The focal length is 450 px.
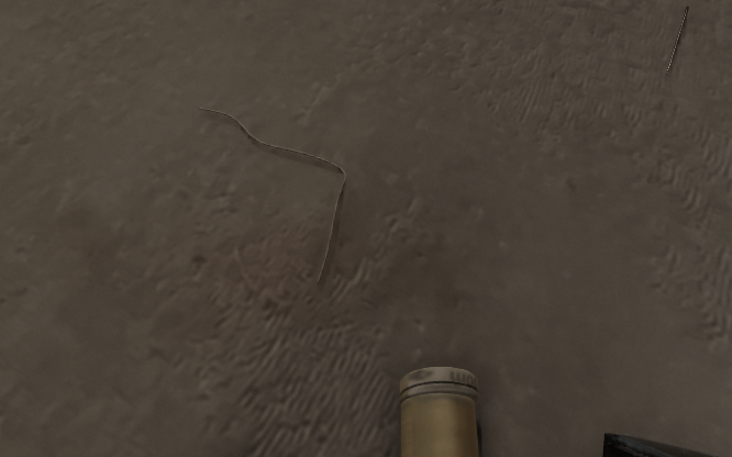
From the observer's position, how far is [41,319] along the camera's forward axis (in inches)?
5.53

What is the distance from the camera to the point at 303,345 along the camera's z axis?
0.395 ft

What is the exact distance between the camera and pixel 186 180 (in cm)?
15.9

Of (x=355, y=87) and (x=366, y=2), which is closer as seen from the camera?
(x=355, y=87)

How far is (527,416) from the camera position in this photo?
103mm

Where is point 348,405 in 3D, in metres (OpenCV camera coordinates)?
(-0.004, 0.045, 0.111)

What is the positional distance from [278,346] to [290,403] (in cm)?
1.6

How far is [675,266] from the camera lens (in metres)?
0.112

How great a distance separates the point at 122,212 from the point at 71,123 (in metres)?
0.050

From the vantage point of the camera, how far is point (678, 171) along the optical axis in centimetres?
12.8

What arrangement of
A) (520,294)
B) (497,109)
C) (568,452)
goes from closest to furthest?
1. (568,452)
2. (520,294)
3. (497,109)

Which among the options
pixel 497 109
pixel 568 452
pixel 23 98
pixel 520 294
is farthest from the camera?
pixel 23 98

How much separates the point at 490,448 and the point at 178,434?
74mm

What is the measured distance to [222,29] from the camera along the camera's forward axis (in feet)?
0.675

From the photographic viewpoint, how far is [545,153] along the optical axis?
5.65 inches

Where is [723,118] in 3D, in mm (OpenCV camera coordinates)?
(116, -36, 133)

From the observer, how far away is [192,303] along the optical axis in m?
0.133

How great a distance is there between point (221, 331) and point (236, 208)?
0.136 feet

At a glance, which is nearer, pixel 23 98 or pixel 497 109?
pixel 497 109

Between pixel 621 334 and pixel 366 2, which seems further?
pixel 366 2

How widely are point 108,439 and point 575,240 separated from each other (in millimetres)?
131

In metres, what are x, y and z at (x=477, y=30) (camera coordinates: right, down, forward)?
(0.046, -0.080, 0.183)
